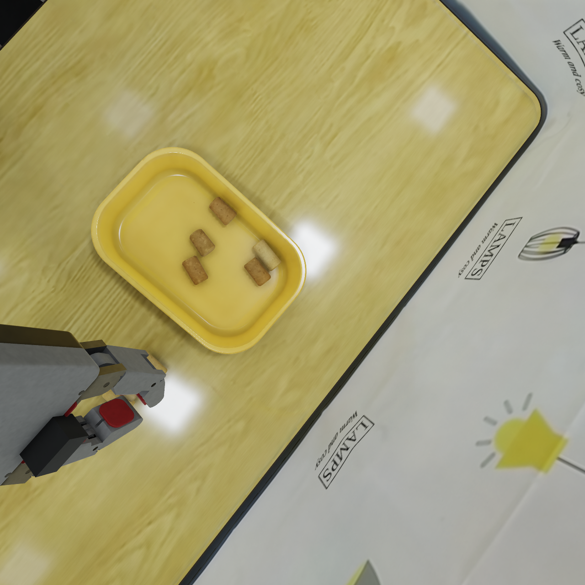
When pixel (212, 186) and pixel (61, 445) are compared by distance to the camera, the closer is pixel (61, 445).
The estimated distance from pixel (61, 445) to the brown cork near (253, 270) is thirty-three centimetres.
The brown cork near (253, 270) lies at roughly sixty-three centimetres from the camera.
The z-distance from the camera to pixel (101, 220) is fifty-six centimetres.
